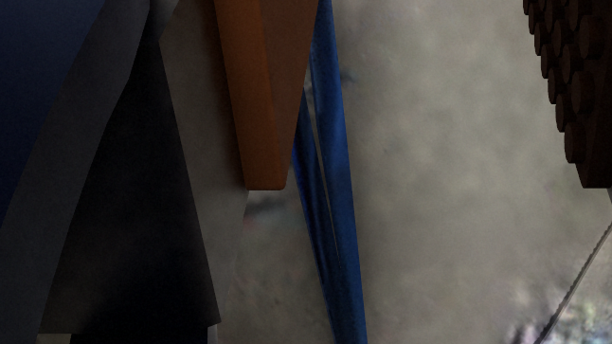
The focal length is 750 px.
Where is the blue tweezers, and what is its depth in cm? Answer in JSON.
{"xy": [351, 315], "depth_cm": 16.9}
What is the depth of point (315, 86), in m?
0.167
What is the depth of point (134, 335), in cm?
5.1
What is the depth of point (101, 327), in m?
0.050
